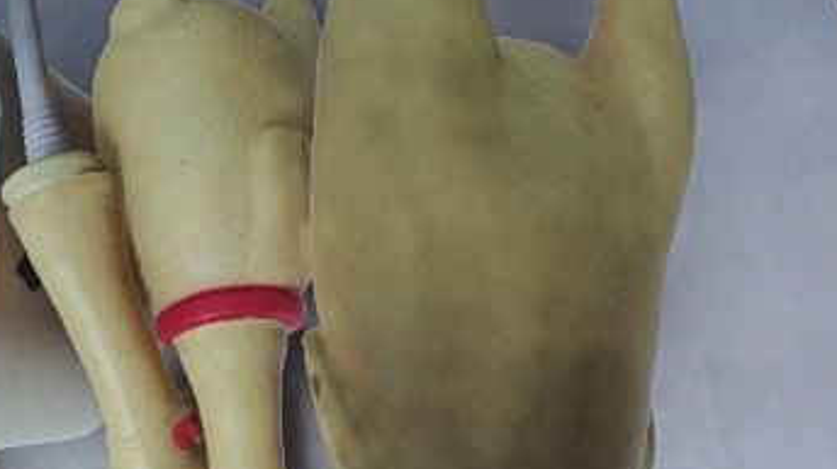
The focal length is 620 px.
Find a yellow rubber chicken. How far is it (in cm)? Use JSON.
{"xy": [529, 261], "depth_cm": 10.3}
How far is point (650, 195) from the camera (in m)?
0.118
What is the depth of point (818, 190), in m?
0.203
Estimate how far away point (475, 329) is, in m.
0.101
